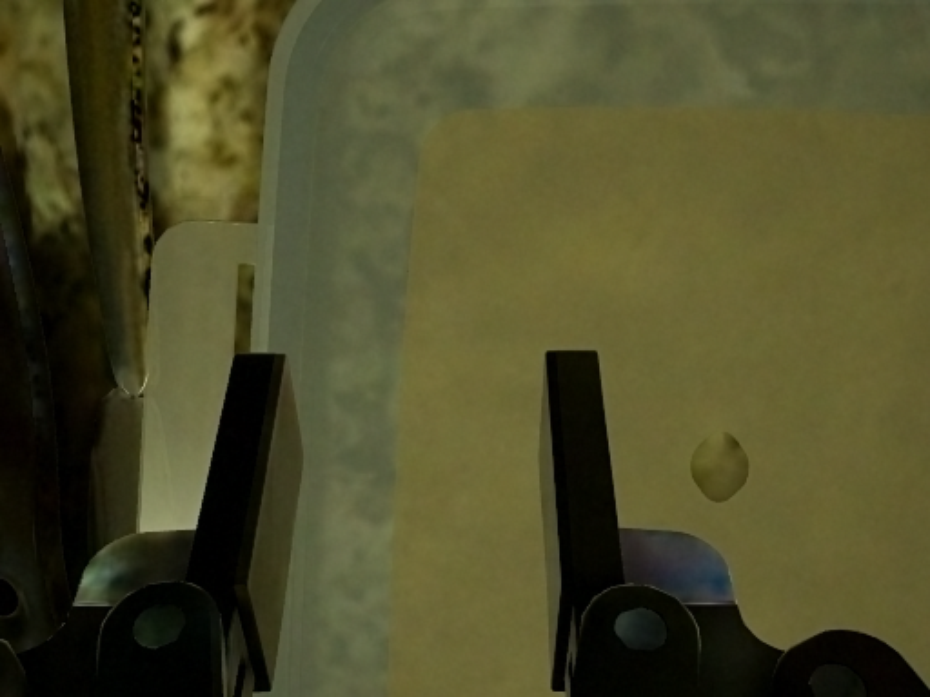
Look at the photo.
how far forward along the tool axis is the spot at [86, 195] relative to the finger tips
Use centimetres. It's 7.3 centimeters.
Would the gripper still be short of the spot at [62, 422] after advancing 8 centimeters in the direction it points? Return a boolean. False
How far is the spot at [129, 160] in front of your fingers, counting only the direction they point? Use centimetres. 7.6 centimeters more.
What lateral offset do the fingertips have to make up to be aligned with the spot at [62, 422]? Use centimetres. About 7.7 centimeters to the left, I think.
does the gripper need to shift right to line up with the spot at [86, 195]
Return a boolean. False
